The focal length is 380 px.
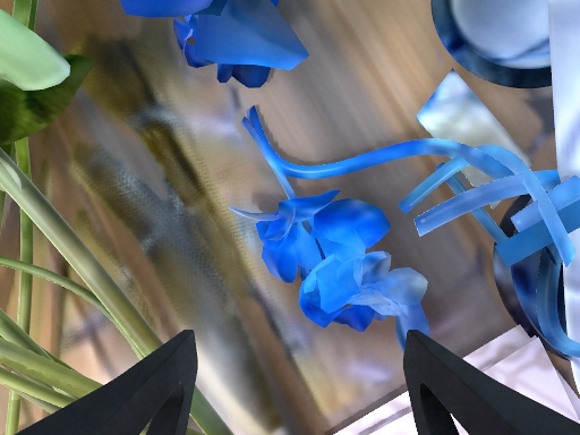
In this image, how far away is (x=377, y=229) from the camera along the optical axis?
15.4 cm

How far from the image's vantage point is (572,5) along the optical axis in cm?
7.4

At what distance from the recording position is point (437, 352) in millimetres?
90

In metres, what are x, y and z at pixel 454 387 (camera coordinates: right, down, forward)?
(0.035, 0.036, 0.079)

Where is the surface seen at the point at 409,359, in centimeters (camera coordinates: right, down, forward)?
(3.4, 4.1, 10.7)

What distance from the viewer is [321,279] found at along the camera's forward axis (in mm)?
150

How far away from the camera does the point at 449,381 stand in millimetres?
81

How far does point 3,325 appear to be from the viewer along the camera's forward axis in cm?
11.5

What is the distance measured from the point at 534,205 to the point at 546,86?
109mm

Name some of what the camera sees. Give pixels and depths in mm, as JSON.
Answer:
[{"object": "thin blue ribbon", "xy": [512, 252], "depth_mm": 93}, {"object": "patterned paper sheet", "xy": [483, 356], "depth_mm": 156}, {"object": "blue flower", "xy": [401, 295], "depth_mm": 149}]

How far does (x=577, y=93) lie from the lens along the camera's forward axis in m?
0.083

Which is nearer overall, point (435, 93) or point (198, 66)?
point (435, 93)

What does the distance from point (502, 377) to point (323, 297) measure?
0.079 meters

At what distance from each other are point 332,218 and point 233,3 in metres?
0.088

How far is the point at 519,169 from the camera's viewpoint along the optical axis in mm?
105

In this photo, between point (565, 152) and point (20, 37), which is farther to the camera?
point (20, 37)

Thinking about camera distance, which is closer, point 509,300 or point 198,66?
point 509,300

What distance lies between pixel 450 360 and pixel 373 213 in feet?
0.252
